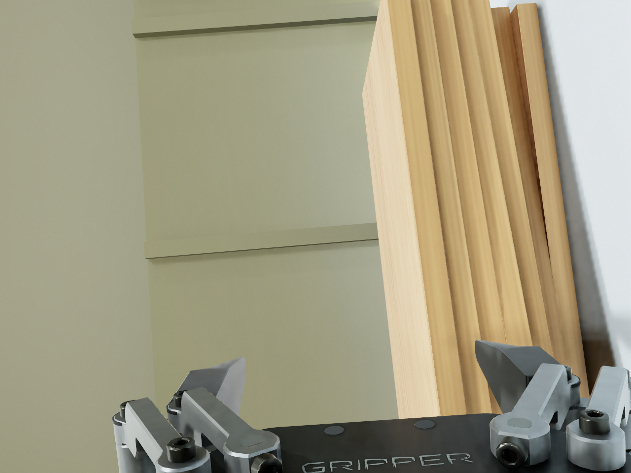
<question>From the camera's point of view, is the tan board @ (553, 204) more than 80 centimetres away? (Y/N)</question>
<answer>N</answer>
<question>How much distance lies between the spot at pixel (162, 427) and the tan board @ (553, 204), point to point? (in centimeters) No need to be exact. Don't use digits.</question>
<answer>twenty-six centimetres</answer>
<question>What is the distance between the camera and the spot at pixel (505, 338)? (in centimeters) No need to be exact. Don't use digits.</question>
<answer>twenty-seven centimetres</answer>
<question>Give the depth of the spot at pixel (586, 422) relative to the camera. (in centimeters) No need to be exact. Don't use digits.</question>
<answer>eleven centimetres</answer>
<question>Need depth of the spot at pixel (605, 379) from the camera. (in centimeters) No need to be exact. Don't use digits.</question>
<answer>fourteen centimetres</answer>
<question>Next: the spot at pixel (578, 325) or the spot at pixel (162, 427), which is closer to the camera?</question>
<answer>the spot at pixel (162, 427)</answer>
<question>How far apart are the spot at pixel (437, 150) and the spot at pixel (578, 325) in real space, point to point? (in centimeters) No need to be exact. Don't use digits.</question>
<answer>twelve centimetres</answer>
